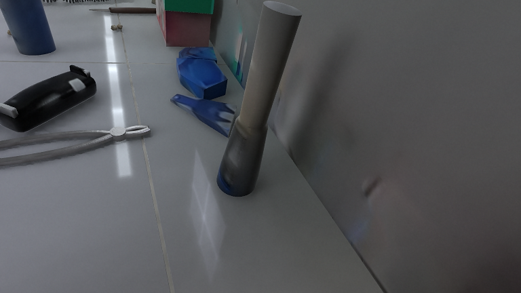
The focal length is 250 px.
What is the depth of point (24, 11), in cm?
36.8
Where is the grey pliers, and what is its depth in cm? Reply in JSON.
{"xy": [110, 135], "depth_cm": 30.9}
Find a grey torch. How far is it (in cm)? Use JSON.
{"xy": [285, 26], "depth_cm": 17.9}
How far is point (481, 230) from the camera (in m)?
0.175
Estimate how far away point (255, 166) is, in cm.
27.4
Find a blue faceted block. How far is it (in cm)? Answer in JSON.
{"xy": [203, 85], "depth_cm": 41.0}
